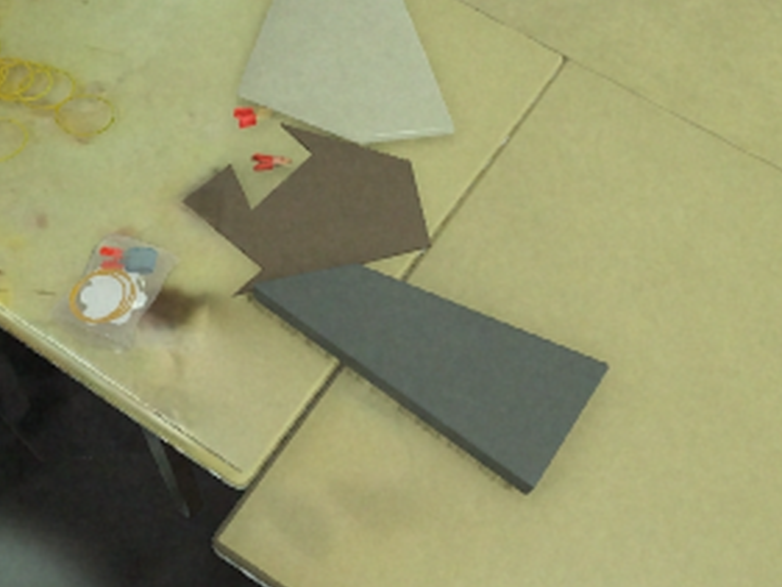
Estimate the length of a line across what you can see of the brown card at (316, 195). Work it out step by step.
Physical size ≈ 18.1 cm
Endpoints: (208, 222), (414, 171)
Size in the image = √((414 - 208)² + (222 - 171)²) = 212 px
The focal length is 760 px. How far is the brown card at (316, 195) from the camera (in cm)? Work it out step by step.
Distance from the camera = focal length × physical size / size in the image = 760 × 18.1 / 212 = 64.9 cm
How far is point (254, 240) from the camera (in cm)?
61.5
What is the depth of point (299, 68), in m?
0.713
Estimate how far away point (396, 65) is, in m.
0.737
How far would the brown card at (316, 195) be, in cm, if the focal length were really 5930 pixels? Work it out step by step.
Distance from the camera = focal length × physical size / size in the image = 5930 × 18.1 / 212 = 506.3 cm
